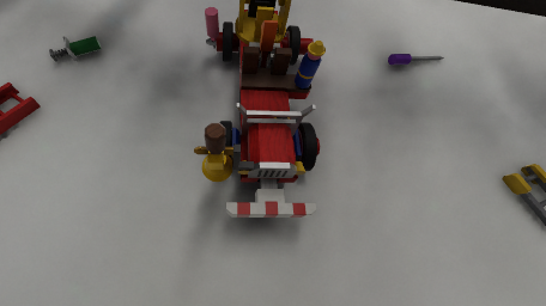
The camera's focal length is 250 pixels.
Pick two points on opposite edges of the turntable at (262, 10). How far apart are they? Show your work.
Real size ≈ 5.1 cm
Edges: (239, 7), (288, 14)
Size in pixels = √((288 - 239)² + (14 - 7)²) = 49 px
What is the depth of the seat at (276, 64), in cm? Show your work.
Real size ≈ 4.1 cm
Edges: (275, 90), (277, 48)
Size in pixels = √((277 - 275)² + (90 - 48)²) = 42 px
Distance = focal length × real size / size in pixels = 250 × 4.1 / 42 = 24.4 cm
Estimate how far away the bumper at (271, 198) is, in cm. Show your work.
Real size ≈ 3.2 cm
Edges: (271, 178), (271, 217)
Size in pixels = 217 - 178 = 39 px
Distance = focal length × real size / size in pixels = 250 × 3.2 / 39 = 20.5 cm
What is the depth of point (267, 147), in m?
0.193
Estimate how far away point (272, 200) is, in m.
0.197
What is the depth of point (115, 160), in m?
0.252
